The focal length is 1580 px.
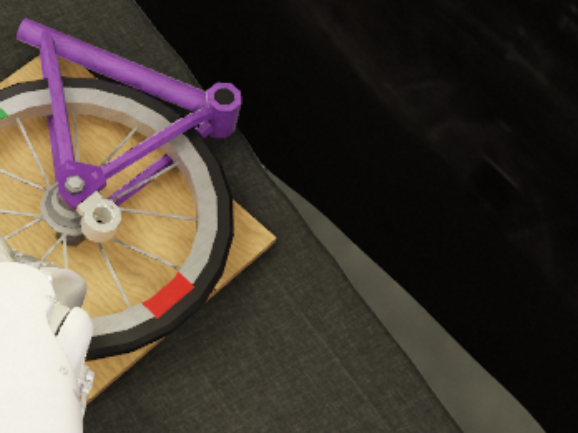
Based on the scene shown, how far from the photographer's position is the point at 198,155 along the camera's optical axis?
1.376 metres

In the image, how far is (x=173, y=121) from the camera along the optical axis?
4.563ft

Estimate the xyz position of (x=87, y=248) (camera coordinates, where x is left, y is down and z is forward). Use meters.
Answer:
(0.175, 0.027, 1.363)

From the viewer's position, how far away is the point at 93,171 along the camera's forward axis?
131.4 centimetres

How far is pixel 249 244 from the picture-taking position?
1.391 meters

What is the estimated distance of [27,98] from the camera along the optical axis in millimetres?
1378

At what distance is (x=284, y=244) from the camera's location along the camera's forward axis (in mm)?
1407

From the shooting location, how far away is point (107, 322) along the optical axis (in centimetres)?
127.8

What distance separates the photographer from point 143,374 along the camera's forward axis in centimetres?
132.1

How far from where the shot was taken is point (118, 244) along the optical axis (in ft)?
4.494

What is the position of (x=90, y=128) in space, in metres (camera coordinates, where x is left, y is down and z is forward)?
(0.181, -0.080, 1.427)

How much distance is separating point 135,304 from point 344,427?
0.205 metres

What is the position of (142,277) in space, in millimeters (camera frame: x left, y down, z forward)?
(127, 53, 1357)
